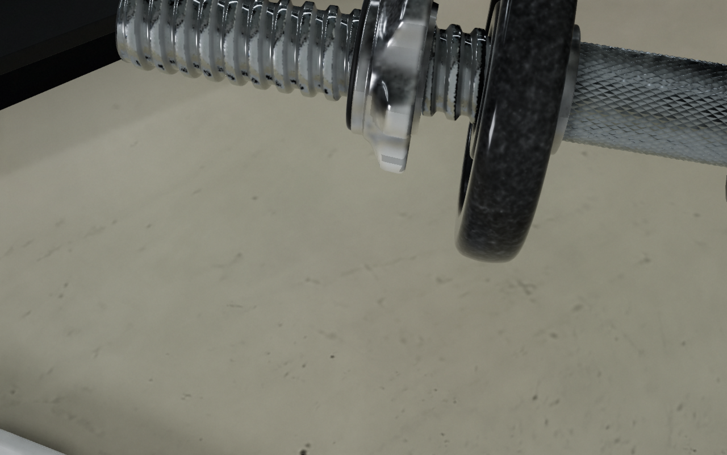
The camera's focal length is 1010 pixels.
In terms of depth, which comes first from the camera: the silver star nut at x=379, y=90 or point x=277, y=364? Tell me briefly. Closer: the silver star nut at x=379, y=90
I need to know: is point x=565, y=449 nearer the camera than the black weight plate at x=498, y=137 is? Answer yes or no. no
Which one is closer up, point x=105, y=63 or point x=378, y=443? Tell me briefly. That's point x=378, y=443.
does point x=538, y=419 exceed 34 centimeters in distance from the camera
Answer yes or no. yes
Let me know the depth of point x=680, y=423. I need it in cm. Tell me briefly. 44.8 centimeters, roughly.
In this picture, how far from the camera is point x=513, y=52, in cm? Tell me briefly. About 21.7 centimeters from the camera.
